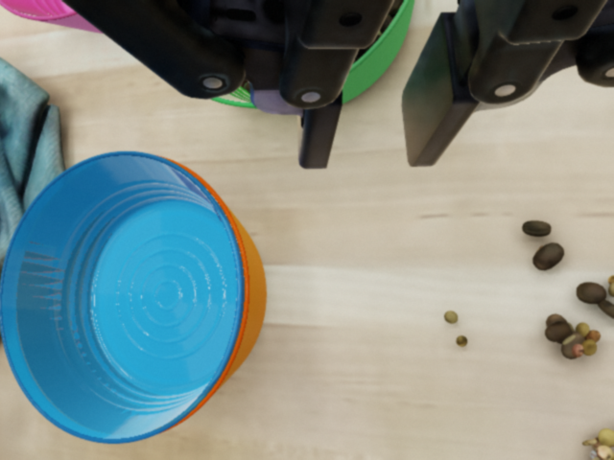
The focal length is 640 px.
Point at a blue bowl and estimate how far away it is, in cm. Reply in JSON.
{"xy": [106, 339], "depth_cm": 31.3}
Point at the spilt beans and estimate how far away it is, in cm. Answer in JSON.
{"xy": [582, 335], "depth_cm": 23.7}
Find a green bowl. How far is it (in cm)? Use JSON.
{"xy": [359, 79], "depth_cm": 25.5}
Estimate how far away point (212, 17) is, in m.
0.114
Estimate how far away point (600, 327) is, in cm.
23.8
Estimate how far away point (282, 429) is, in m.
0.283
